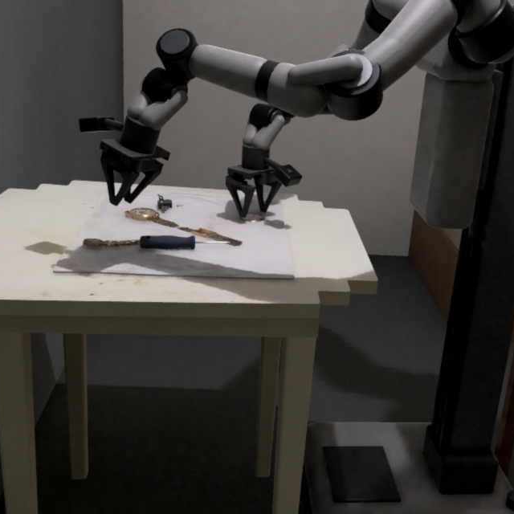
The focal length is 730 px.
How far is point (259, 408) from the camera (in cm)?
185.4
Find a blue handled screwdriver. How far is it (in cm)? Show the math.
Pixel: (155, 240)
Opposite edges: (139, 242), (231, 242)
Size in the image = 231 - 139 = 92 px
Physical size ≈ 16.4 cm
Depth = focal length * physical size / size in the image = 730 * 16.4 / 92 = 130.1 cm
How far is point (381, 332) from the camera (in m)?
2.832
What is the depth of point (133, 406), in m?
2.191
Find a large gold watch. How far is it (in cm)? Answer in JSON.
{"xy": [148, 216], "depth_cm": 145.9}
